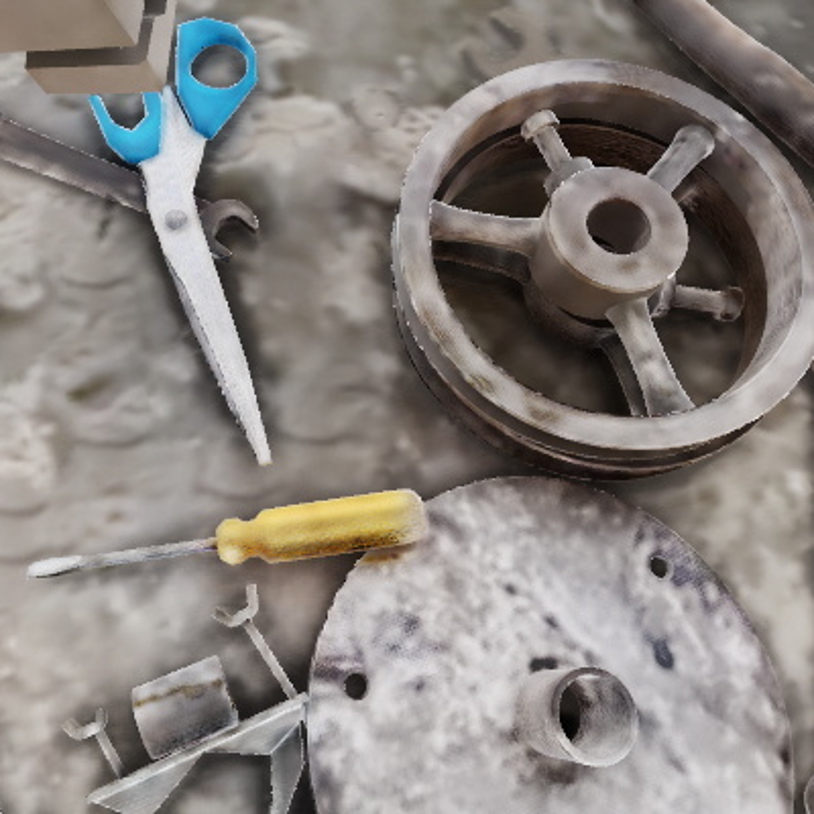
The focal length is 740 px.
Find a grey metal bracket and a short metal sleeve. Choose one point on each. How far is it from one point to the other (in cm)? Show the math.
Grey metal bracket: at (145, 782), depth ≈ 20.8 cm
Short metal sleeve: at (206, 690), depth ≈ 21.3 cm
Gap in the image plane ≈ 2.9 cm
Depth gap = 21.3 - 20.8 = 0.5 cm
Straight-line distance = √(gap in the image plane² + depth gap²) = √(2.9² + 0.5²) = 2.9 cm
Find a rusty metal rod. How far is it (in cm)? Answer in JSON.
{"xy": [776, 86], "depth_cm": 30.5}
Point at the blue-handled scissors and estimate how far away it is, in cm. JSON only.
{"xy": [167, 135], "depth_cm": 29.0}
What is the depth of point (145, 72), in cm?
8.2
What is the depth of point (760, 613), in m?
0.251
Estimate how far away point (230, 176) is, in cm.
29.5
